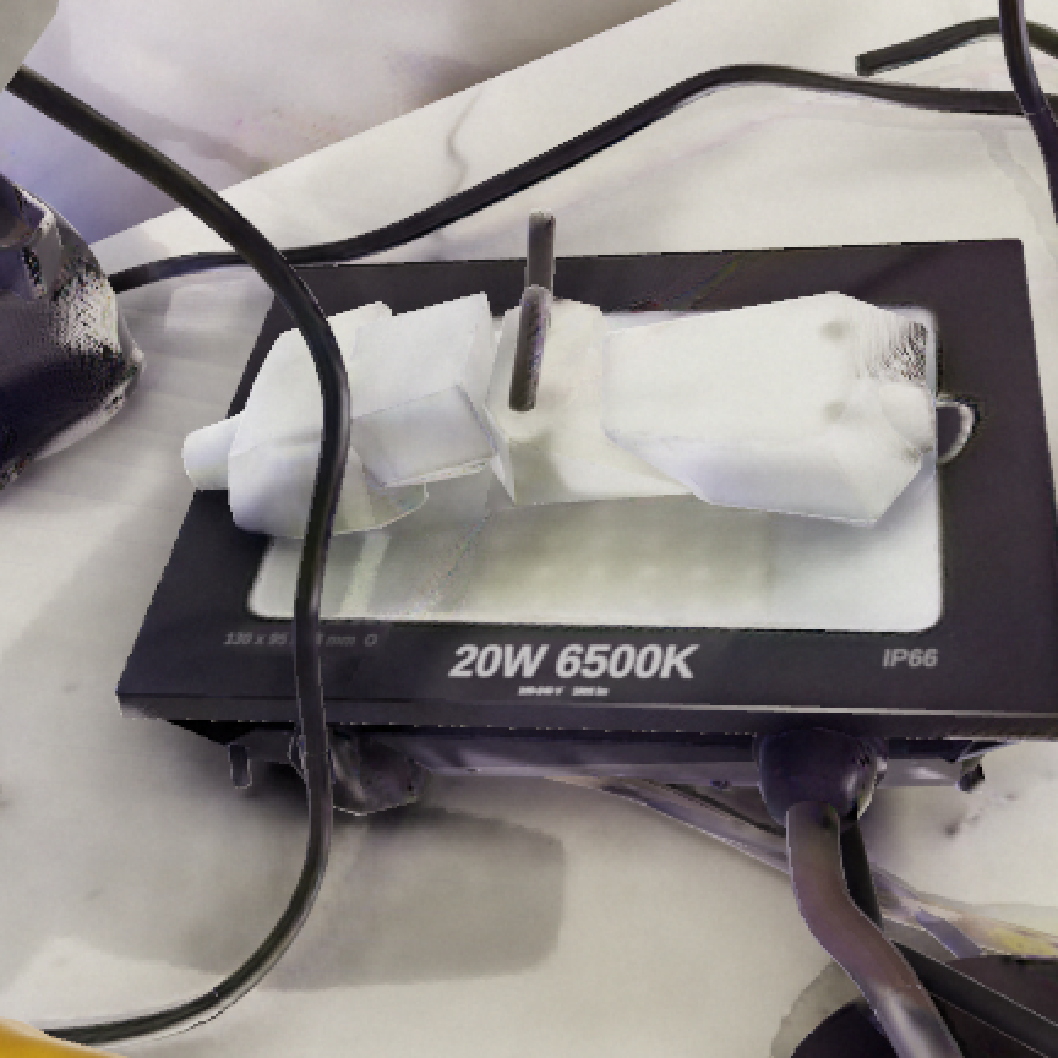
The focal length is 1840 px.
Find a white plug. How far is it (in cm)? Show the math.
Position in the image: (699, 400)
Edges: (497, 347), (926, 452)
Span in the image = √((926 - 497)² + (452 - 347)²) = 442 px
Physical span ≈ 5.8 cm
Depth = focal length · physical span / span in the image = 1840 · 5.8 / 442 = 24.1 cm
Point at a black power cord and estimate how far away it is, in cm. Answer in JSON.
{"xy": [224, 219], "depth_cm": 23.3}
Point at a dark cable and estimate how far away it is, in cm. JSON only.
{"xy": [831, 902], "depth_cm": 20.6}
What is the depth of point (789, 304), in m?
0.252
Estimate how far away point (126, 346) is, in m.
0.322
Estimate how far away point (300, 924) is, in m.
0.231
